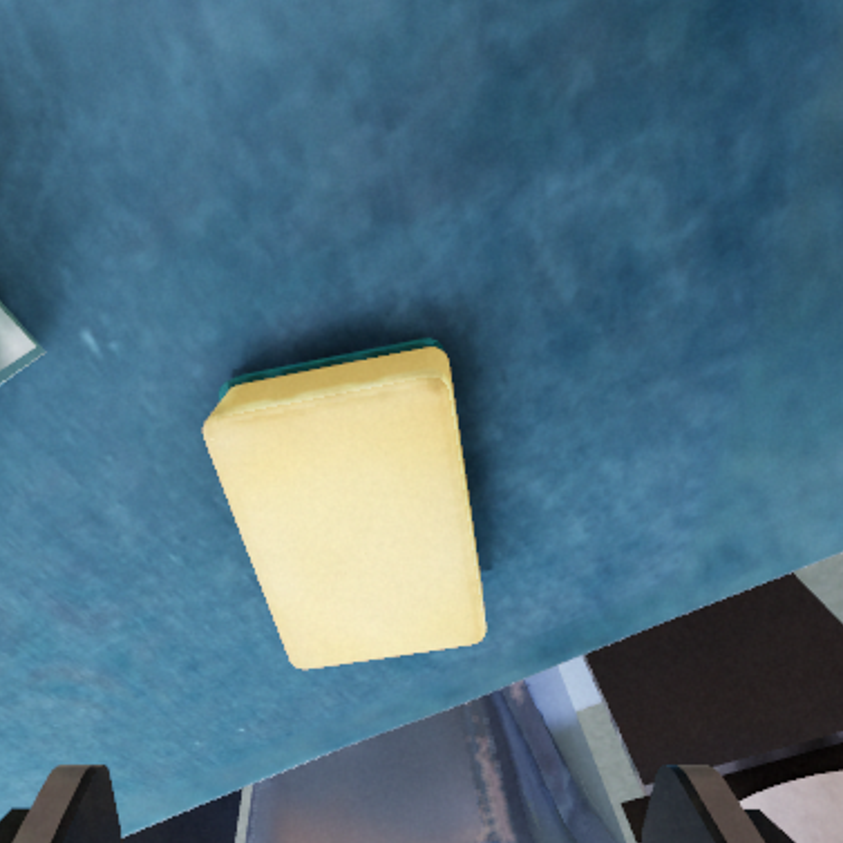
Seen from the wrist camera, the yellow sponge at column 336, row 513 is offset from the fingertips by 10 millimeters to the left.
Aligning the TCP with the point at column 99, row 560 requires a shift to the left.
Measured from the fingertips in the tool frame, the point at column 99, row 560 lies 105 millimeters to the left, 42 millimeters down and 129 millimeters forward.
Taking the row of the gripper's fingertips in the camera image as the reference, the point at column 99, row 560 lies above it.
